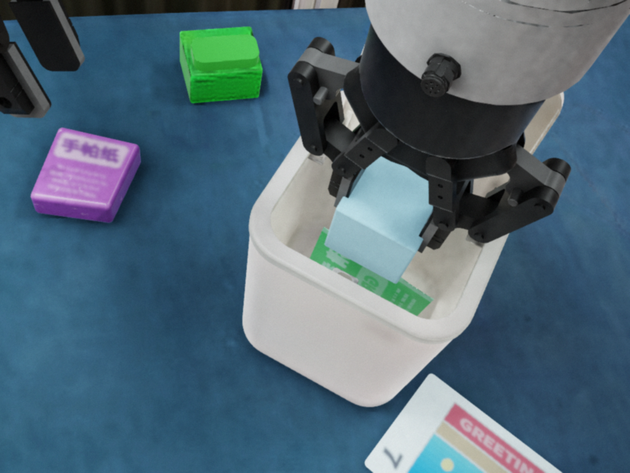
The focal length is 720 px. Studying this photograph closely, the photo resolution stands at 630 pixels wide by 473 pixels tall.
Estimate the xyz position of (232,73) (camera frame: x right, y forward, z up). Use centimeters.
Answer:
(-7.1, 62.1, 14.0)

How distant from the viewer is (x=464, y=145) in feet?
0.906

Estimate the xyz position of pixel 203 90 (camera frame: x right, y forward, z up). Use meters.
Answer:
(-0.098, 0.632, 0.128)

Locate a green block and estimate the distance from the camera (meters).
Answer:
(236, 58), 0.614 meters

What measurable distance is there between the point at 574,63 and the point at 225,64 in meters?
0.428

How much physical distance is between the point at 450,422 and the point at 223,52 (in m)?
0.354

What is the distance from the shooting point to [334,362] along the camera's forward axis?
482 millimetres

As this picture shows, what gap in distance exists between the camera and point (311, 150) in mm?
371

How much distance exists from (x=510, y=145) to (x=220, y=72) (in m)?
0.377

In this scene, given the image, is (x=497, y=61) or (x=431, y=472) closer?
(x=497, y=61)

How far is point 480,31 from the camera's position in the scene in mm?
213

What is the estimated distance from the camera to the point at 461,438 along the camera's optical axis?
0.538 meters

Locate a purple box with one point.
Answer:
(98, 185)

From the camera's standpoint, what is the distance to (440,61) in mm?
227

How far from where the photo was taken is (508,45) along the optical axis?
215 mm

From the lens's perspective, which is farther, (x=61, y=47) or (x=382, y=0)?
(x=61, y=47)

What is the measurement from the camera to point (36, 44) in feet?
1.144

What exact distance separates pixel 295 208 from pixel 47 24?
0.243 meters

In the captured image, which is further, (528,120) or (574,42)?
(528,120)
